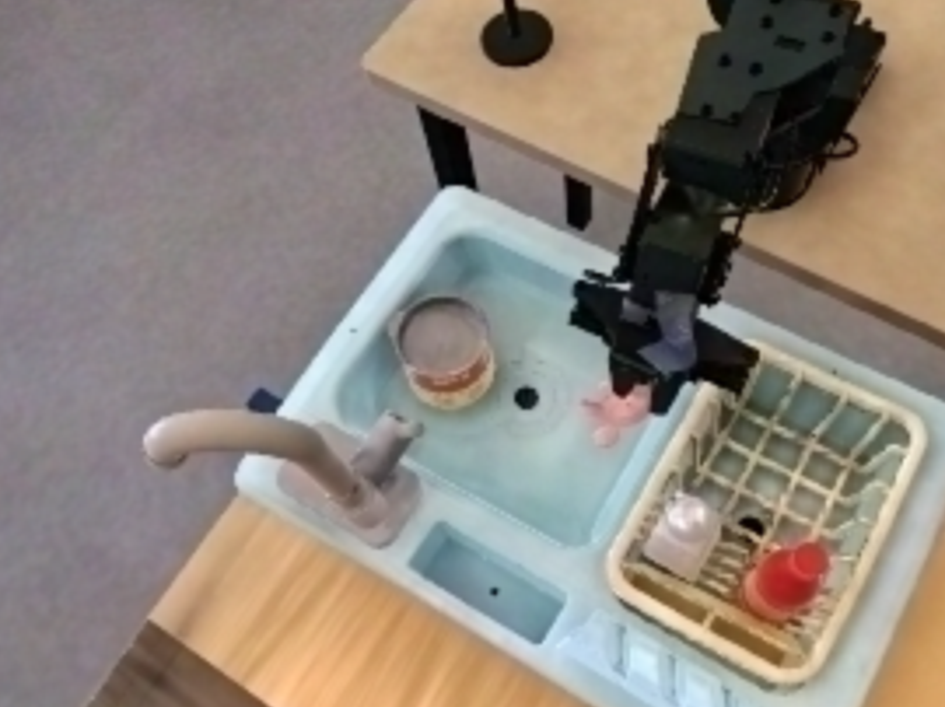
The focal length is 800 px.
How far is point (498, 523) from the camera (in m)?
0.494
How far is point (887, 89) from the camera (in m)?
0.732
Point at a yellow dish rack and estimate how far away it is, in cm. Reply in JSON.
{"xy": [722, 624], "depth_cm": 49.0}
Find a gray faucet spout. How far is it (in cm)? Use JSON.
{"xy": [190, 432], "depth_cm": 35.8}
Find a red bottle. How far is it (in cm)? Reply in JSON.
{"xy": [782, 575], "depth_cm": 41.6}
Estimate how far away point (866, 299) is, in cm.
65.5
